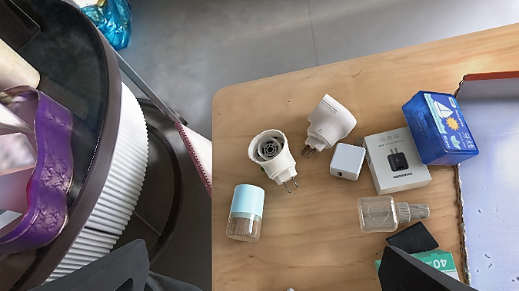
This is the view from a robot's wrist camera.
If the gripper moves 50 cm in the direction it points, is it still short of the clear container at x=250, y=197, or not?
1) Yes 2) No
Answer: 2
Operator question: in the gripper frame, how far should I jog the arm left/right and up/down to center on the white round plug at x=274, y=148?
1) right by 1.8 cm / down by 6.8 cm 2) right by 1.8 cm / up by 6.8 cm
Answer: 1
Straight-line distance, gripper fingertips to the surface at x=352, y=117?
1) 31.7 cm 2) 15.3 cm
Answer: 1
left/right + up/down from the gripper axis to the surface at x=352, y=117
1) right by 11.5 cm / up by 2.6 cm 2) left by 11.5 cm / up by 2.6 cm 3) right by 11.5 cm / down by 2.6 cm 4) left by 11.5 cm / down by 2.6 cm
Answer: 3
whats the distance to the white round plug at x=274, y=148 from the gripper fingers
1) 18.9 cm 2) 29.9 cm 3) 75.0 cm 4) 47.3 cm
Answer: 2
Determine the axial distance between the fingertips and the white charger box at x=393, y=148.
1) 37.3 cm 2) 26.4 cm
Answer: 2
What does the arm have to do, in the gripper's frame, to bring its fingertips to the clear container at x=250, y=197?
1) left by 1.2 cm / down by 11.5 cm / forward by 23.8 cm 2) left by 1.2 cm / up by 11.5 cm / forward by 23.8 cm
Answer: 1
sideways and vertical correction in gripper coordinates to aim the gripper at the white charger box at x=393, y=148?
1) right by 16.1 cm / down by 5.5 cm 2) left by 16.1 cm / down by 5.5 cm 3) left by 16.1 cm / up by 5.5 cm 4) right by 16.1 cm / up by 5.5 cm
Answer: 1
